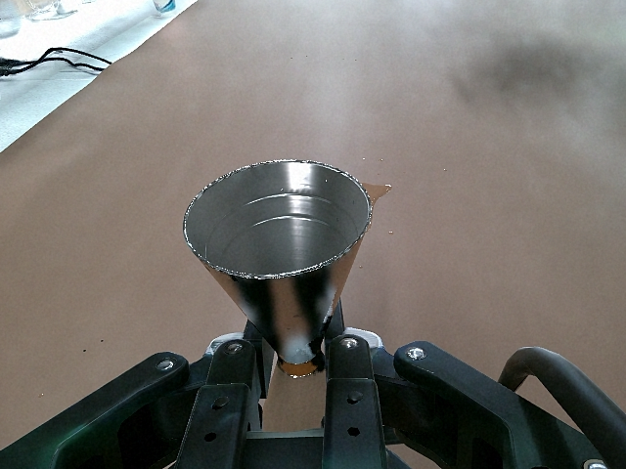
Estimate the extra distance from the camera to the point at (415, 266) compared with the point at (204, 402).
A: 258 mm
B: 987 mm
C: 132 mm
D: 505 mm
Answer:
A
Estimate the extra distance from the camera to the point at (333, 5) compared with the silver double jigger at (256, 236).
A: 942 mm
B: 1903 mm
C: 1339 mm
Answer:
A
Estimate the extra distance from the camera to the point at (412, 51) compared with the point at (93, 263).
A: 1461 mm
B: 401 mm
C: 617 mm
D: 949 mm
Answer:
B
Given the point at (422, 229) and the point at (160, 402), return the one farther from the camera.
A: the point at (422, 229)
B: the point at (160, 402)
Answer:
A
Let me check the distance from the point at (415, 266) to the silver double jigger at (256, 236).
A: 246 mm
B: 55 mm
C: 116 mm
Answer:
A
